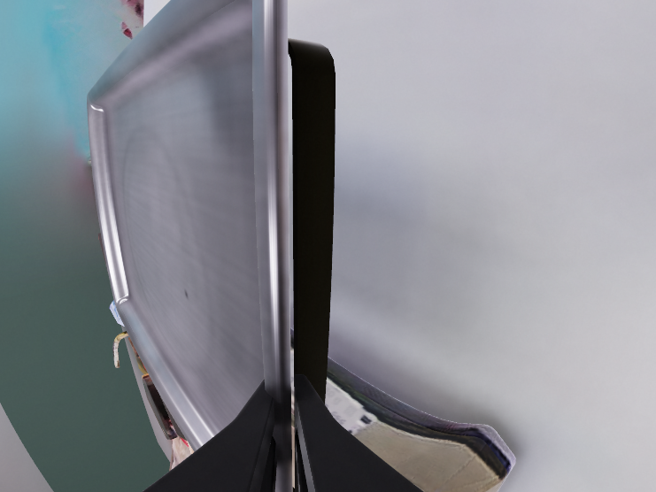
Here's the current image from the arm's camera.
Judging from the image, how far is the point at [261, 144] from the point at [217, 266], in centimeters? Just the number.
8.4
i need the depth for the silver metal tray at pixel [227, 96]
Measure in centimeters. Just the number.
10.6
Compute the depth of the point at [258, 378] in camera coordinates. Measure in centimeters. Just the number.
13.2
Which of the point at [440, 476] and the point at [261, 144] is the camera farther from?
point at [440, 476]
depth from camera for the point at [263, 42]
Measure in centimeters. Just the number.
5.8
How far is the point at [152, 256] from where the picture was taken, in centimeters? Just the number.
22.4
